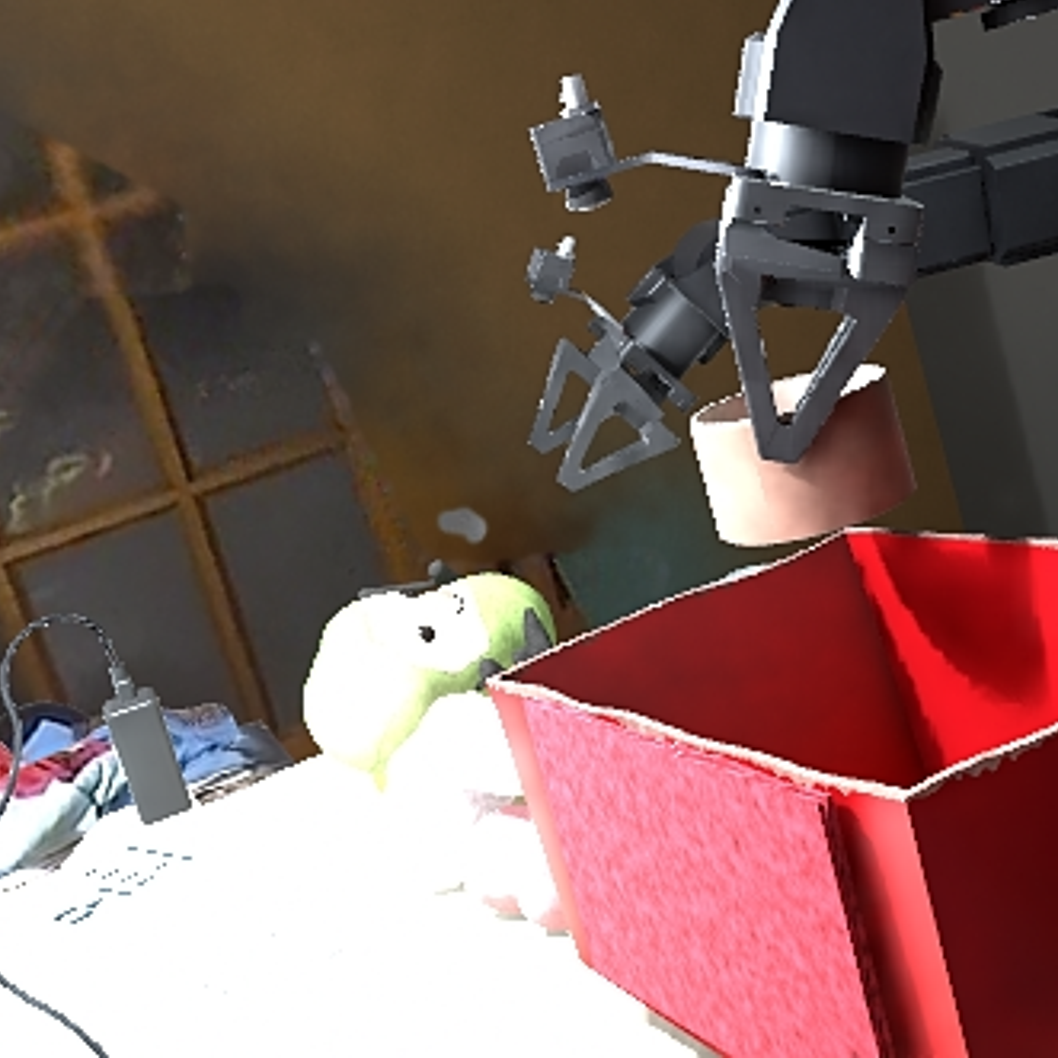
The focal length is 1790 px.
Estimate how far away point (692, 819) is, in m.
0.55
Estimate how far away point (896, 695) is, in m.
0.78
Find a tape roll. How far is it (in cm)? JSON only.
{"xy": [835, 497], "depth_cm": 66.4}
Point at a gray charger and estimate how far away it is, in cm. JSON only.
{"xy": [135, 746], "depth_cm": 93.8}
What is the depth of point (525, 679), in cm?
70.1
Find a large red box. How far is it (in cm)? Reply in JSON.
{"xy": [944, 855], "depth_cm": 46.0}
